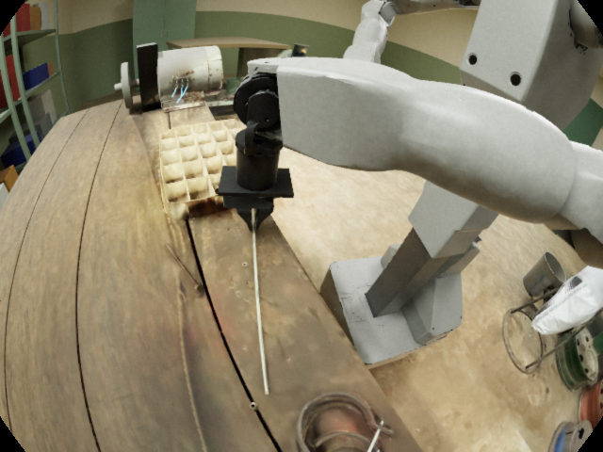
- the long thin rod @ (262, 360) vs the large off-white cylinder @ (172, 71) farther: the large off-white cylinder
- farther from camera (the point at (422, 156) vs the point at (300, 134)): the point at (300, 134)
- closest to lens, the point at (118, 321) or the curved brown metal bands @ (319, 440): the curved brown metal bands @ (319, 440)
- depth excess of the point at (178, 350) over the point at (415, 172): 52 mm
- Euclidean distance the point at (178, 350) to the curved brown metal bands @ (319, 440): 194 mm
